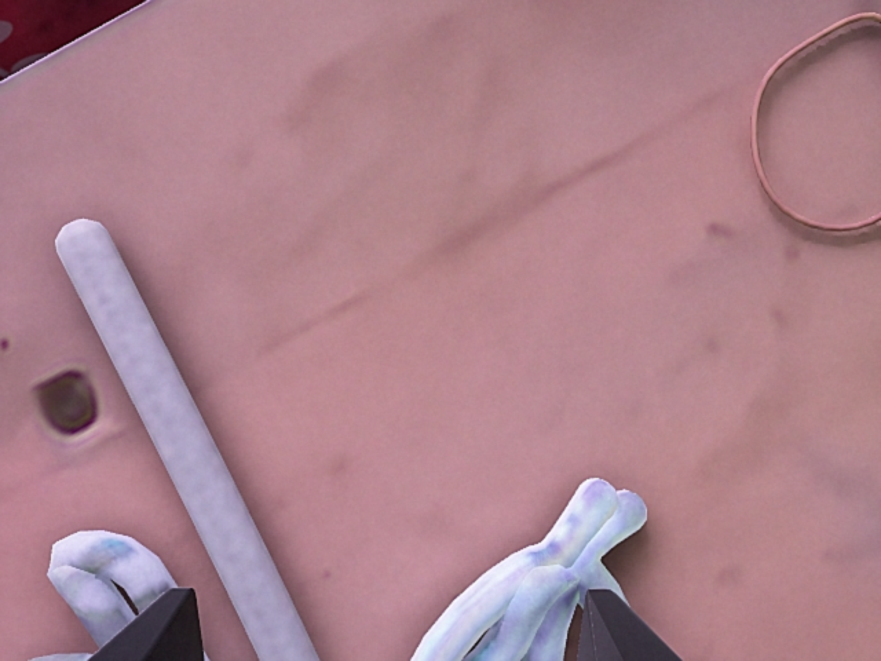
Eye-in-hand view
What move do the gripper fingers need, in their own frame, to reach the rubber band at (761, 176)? From the current fingertip position, the rubber band at (761, 176) is reached by moving 5.5 centimetres to the right, 4.3 centimetres up and 4.5 centimetres forward.
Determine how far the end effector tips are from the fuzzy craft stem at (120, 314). Straight-line range from the fingertips to the fuzzy craft stem at (120, 314): 5.7 centimetres.
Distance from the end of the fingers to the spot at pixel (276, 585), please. Measured from the fingertips, the spot at pixel (276, 585) is 2.5 centimetres away.
